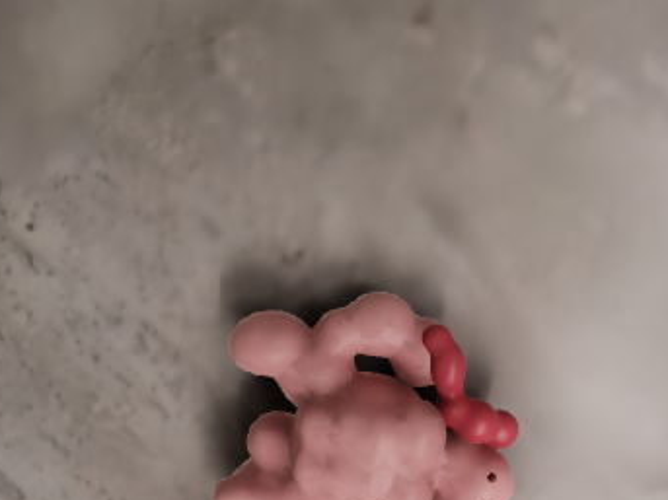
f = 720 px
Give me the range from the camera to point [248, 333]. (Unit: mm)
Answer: 159 mm
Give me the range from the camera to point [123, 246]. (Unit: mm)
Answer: 176 mm
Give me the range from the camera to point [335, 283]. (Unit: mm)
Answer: 175 mm
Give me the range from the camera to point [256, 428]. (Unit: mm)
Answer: 166 mm
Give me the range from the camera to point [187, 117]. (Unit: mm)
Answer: 172 mm
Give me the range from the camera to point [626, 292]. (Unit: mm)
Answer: 171 mm
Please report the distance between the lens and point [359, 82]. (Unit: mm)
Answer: 168 mm
